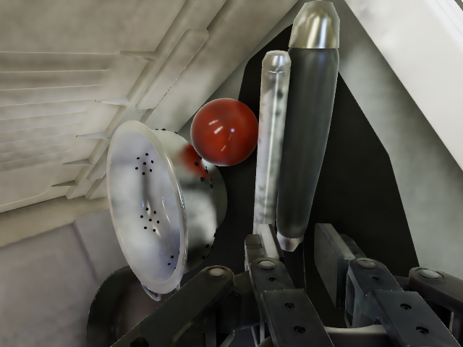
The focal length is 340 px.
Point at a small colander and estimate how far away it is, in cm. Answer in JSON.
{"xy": [153, 231], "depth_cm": 24.2}
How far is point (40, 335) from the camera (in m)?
0.247
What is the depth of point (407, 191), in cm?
14.8
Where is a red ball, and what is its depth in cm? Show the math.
Pixel: (228, 131)
Edge pixels: (224, 98), (224, 166)
Apparent size = 166 - 98 = 68 px
Real size ≈ 3.6 cm
Distance = focal length × real size / apparent size = 340 × 3.6 / 68 = 18.0 cm
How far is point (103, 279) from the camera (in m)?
0.284
